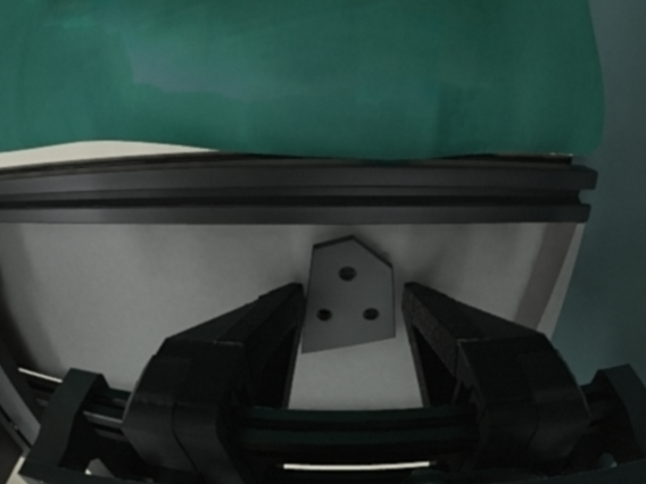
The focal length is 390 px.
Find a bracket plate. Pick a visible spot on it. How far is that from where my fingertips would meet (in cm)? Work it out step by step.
Where the fingertips would meet: at (350, 292), depth ≈ 15.4 cm
Bracket plate: at (316, 332), depth ≈ 15.9 cm
Ahead = object depth - fingertip depth = 15.9 - 15.4 = 0.5 cm
Right of the fingertips ≈ -1.4 cm
Down from the fingertips ≈ 1.8 cm
Total distance = √(ahead² + right² + down²) = √(0.5² + (-1.4)² + 1.8²) = 2.3 cm
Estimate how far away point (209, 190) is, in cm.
12.1
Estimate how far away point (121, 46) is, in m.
0.098
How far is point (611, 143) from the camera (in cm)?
10.7
